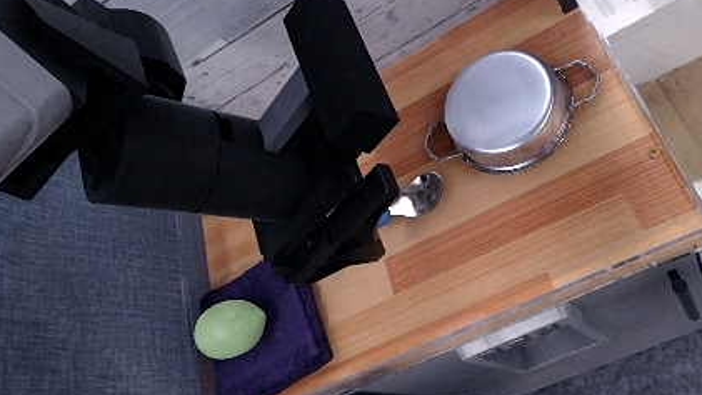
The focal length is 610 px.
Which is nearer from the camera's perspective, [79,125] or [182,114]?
[79,125]

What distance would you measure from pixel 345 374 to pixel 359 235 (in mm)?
136

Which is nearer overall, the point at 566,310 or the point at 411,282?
the point at 411,282

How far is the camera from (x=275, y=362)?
501 mm

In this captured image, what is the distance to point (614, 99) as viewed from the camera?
0.43m

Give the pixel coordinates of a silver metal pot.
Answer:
(486, 99)

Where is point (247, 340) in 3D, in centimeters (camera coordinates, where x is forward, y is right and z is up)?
(49.3, -7.9, -11.1)

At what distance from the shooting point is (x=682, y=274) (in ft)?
1.76

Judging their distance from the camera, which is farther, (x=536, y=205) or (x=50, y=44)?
(x=536, y=205)

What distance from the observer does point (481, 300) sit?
0.44m

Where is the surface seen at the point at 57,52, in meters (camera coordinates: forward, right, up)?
(0.246, -0.112, 0.056)

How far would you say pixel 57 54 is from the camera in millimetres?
246

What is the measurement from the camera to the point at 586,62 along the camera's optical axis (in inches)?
17.69

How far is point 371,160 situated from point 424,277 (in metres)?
0.12

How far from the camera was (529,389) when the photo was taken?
912 mm

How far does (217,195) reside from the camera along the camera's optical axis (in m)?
0.32

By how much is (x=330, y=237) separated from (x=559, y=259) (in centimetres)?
16.7

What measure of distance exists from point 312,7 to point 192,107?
0.262ft
